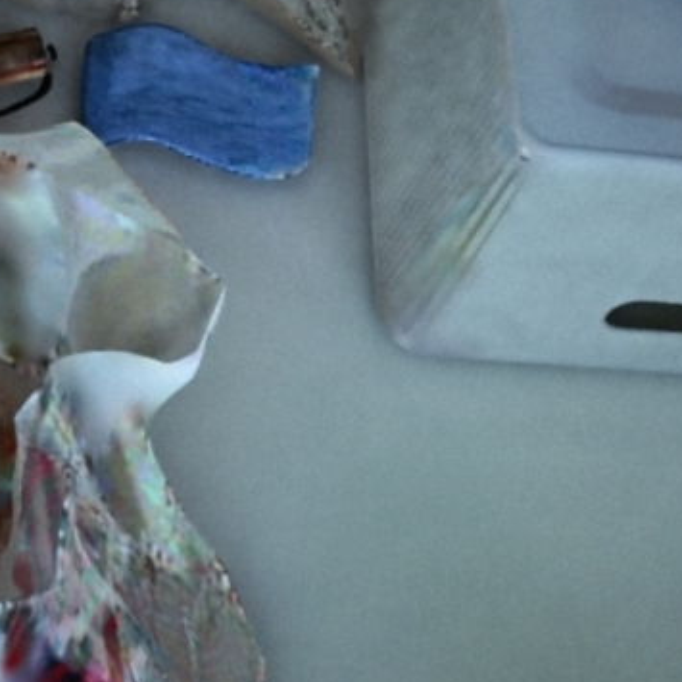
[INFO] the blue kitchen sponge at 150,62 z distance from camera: 62.2 cm
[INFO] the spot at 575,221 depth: 52.8 cm
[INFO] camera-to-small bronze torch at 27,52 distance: 60.9 cm
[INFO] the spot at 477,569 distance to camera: 58.8 cm
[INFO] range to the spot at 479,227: 53.3 cm
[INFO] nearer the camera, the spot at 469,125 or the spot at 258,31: the spot at 469,125
